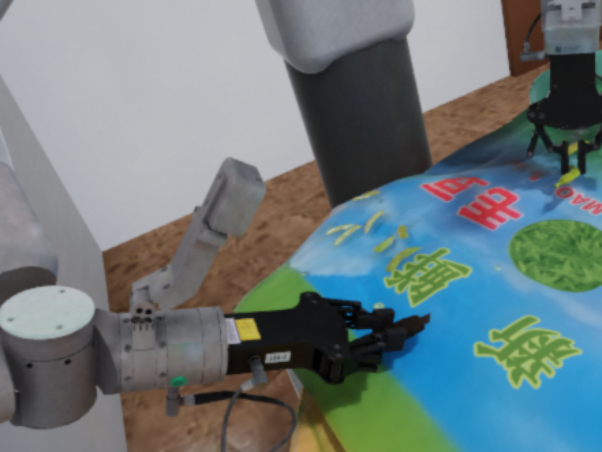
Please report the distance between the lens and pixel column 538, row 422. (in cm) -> 46.2 cm.
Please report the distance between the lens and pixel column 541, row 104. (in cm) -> 64.7 cm.
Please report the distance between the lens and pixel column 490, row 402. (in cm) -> 49.0 cm.
